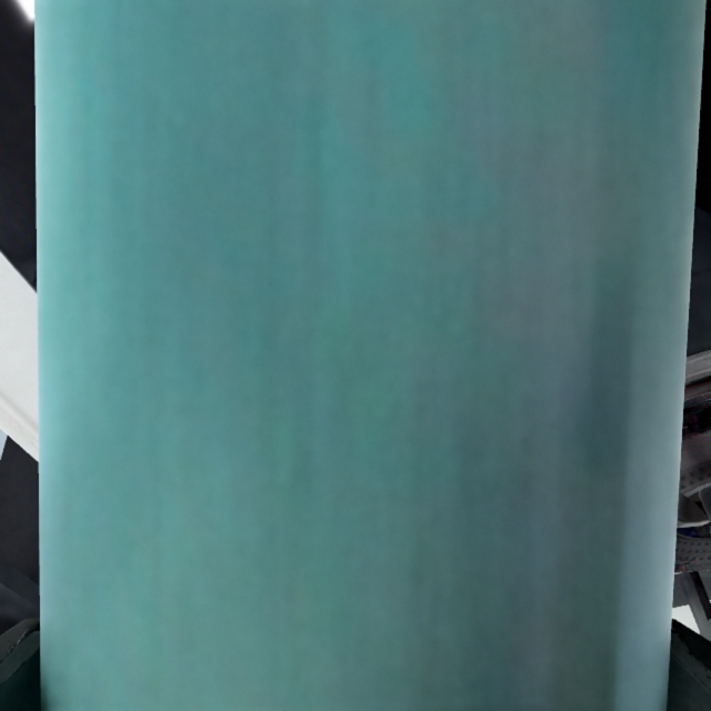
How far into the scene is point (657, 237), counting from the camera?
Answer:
Roughly 6.4 centimeters.
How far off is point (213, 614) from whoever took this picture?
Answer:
Roughly 5.8 centimeters.
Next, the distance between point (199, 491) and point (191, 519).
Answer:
Roughly 0.2 centimeters.
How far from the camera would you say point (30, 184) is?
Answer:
Roughly 24.4 centimeters.
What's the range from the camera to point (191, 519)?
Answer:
Roughly 5.8 centimeters.
